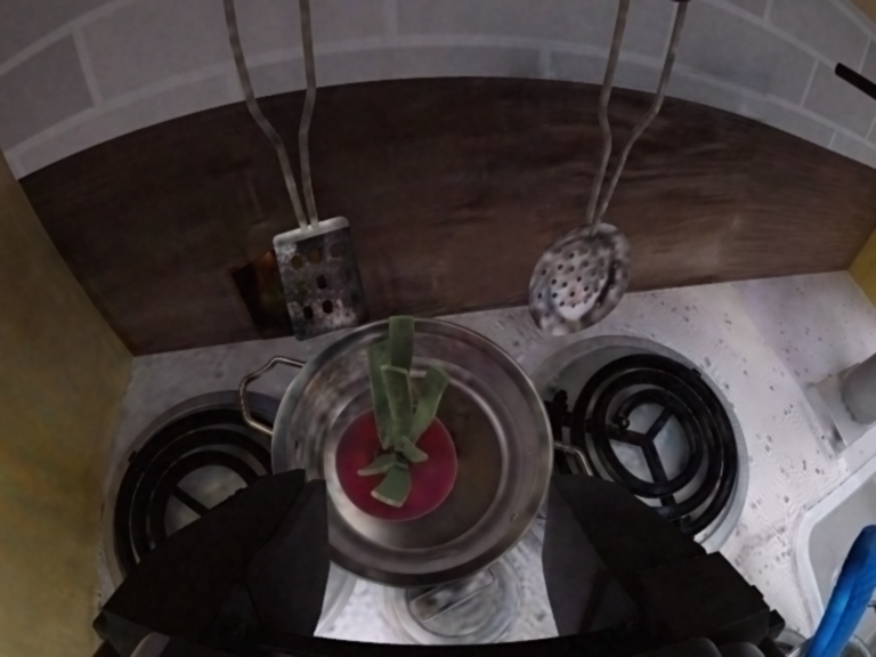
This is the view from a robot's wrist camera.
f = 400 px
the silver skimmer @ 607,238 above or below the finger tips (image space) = above
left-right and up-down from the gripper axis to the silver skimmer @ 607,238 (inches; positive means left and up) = (-2.4, 2.4)
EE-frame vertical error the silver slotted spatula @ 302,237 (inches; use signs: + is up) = 2.4
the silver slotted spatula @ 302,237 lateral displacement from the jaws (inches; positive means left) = 1.7
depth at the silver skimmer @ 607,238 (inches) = 5.3
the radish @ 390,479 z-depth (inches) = 3.7
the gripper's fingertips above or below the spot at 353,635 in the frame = above
